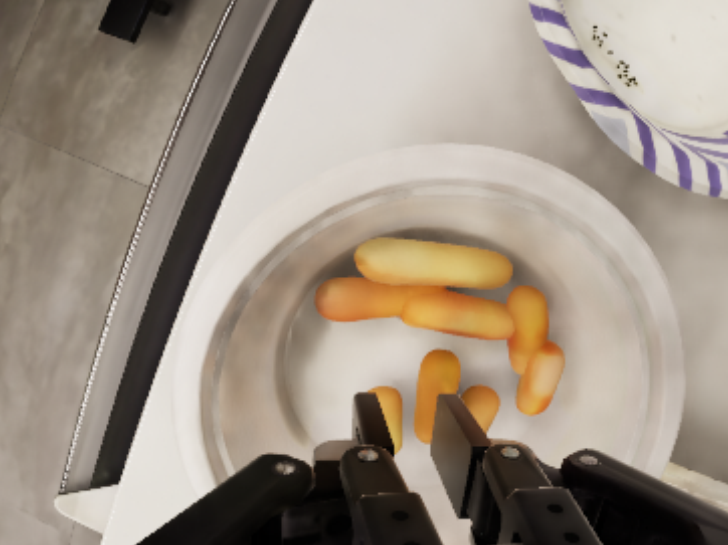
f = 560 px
Where does the carrot seen at column 546, row 369 sit, left or right, with respect to the gripper? Use a full sentence.
Measured against the claw, the carrot seen at column 546, row 369 lies right.

Tell me the sideways distance I'd have to cover to line up with point column 656, row 67. Use a full sentence.
I need to move sideways to line up with point column 656, row 67, and the move is 0.101 meters right.

Relative to the gripper, where exactly is point column 188, row 149: left/right, above/below, ahead/behind? Use a full sentence.
Relative to the gripper's fingertips, point column 188, row 149 is positioned 0.081 meters left, 0.086 meters up and 0.099 meters forward.

Compute the depth of the carrot seen at column 546, row 369 in camera coordinates. Use a full sentence.
The range from the camera to the carrot seen at column 546, row 369 is 0.183 meters.

How far does the TCP still need to travel forward to reach the level of point column 656, row 67? Use a full sentence.
The forward distance from the fingertips along the approach axis to point column 656, row 67 is 0.030 meters.

